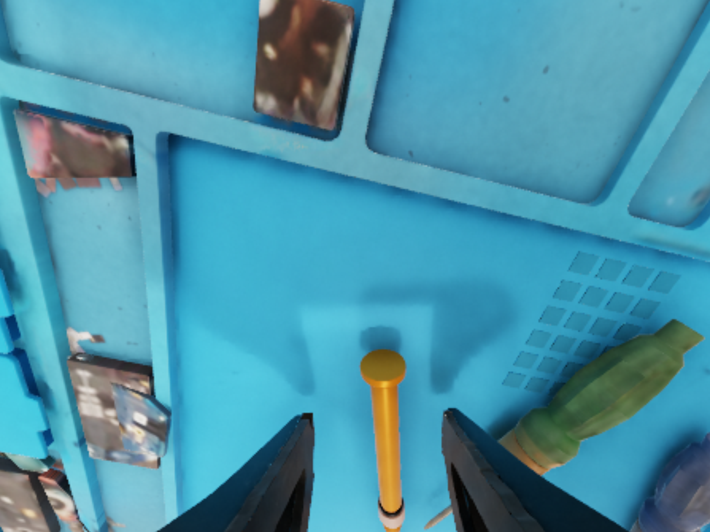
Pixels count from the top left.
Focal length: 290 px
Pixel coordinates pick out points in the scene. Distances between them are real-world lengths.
How far apart, point to point, are pixel column 183, row 215 and pixel column 219, row 420?
Answer: About 7.5 cm, straight-line.
the dark board at column 13, row 497 or pixel column 183, row 215 nearer to camera
Answer: It looks like pixel column 183, row 215 is nearer.
Please estimate how far the dark board at column 13, row 497 lies from the orange screwdriver at column 386, row 369.
Answer: Somewhere around 17.3 cm.
depth of pixel column 75, row 281
Answer: Roughly 8.5 cm.
Could you tell me how far apart pixel column 212, row 400 and pixel column 75, row 281 really are?
Answer: Around 5.5 cm, point to point.
distance from pixel column 642, row 272 to pixel column 615, row 399?
Answer: Straight line: 3.4 cm.
